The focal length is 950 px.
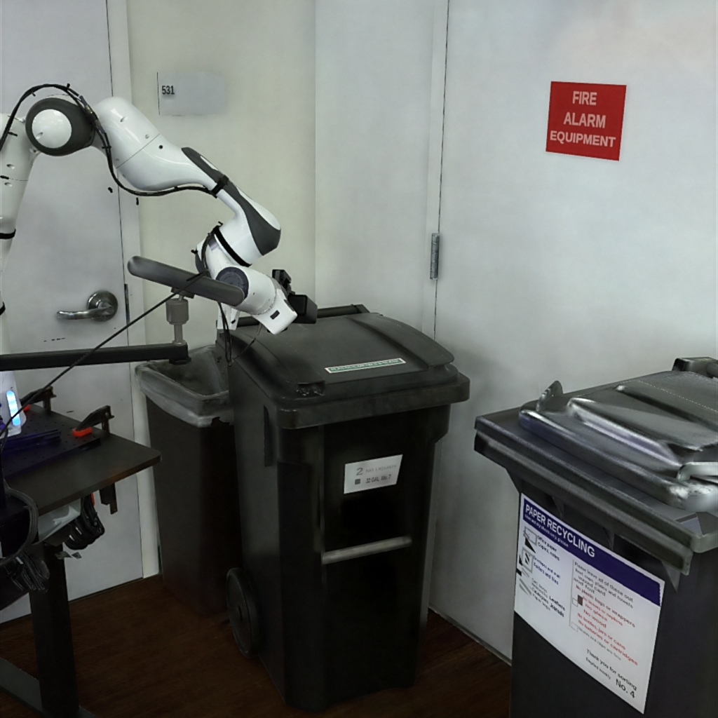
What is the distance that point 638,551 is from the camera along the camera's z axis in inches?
55.17

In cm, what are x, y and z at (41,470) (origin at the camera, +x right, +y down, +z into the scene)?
(-62.8, 21.9, 187.8)

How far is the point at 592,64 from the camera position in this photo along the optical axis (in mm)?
2022

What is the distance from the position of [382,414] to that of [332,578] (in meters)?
0.47

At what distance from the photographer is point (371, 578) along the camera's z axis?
7.679 feet

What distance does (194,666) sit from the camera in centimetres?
255.0

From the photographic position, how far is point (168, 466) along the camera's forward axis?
2.73 meters

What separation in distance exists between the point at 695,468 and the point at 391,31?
1.65m

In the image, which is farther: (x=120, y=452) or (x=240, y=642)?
(x=240, y=642)

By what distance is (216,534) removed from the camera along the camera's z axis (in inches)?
105.52

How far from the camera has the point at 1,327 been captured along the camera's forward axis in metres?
1.88

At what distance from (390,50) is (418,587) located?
1415mm

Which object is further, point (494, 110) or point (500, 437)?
point (494, 110)

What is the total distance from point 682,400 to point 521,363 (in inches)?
32.77

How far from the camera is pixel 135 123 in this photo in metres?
1.78

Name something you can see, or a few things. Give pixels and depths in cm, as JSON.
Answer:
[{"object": "clamp", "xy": [82, 430], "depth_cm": 201.1}, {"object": "black bin", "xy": [346, 556], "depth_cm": 225.5}]

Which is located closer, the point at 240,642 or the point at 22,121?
the point at 22,121

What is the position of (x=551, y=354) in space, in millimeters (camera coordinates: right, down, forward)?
(458, -11, 2265)
